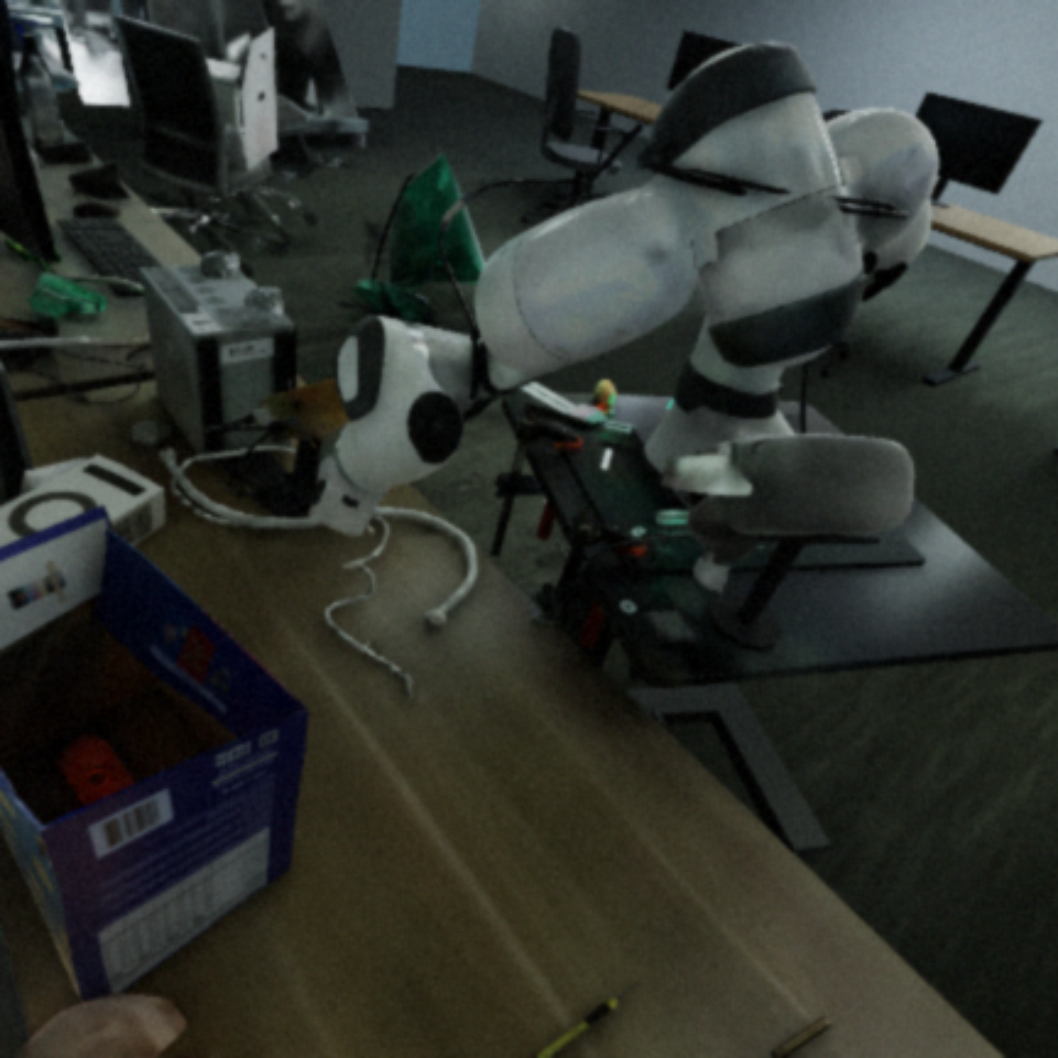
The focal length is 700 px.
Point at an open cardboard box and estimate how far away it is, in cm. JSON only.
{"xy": [108, 900], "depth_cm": 44.4}
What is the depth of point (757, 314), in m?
0.486
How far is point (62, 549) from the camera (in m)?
0.554
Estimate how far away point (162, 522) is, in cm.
90.0
